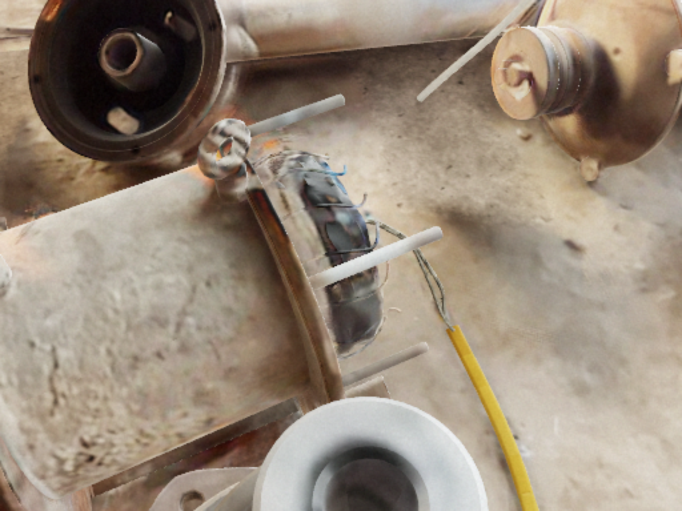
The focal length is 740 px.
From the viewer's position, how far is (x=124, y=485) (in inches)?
27.06

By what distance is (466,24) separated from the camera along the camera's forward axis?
1.040 m

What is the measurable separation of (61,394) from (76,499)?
177 millimetres

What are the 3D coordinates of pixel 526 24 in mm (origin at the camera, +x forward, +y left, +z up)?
(1060, -267, 332)

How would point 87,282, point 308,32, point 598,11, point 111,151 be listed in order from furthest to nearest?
point 308,32
point 111,151
point 598,11
point 87,282

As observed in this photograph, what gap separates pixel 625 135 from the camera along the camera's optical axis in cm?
84.8

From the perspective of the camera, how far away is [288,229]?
562mm

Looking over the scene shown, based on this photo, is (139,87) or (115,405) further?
(139,87)

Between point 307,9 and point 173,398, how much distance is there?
648 millimetres

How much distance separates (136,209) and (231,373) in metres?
0.138

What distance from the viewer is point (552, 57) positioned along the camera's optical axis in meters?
0.792

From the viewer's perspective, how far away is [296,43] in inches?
40.07

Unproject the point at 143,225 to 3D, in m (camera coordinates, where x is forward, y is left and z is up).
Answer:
(0.525, 0.141, 0.021)

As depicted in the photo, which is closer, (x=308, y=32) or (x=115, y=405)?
(x=115, y=405)

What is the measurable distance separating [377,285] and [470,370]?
21.2 centimetres

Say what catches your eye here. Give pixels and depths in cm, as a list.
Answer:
- yellow cable (505, 439): 72.0 cm

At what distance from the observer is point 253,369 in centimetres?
53.6

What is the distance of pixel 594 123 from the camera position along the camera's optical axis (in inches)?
33.91
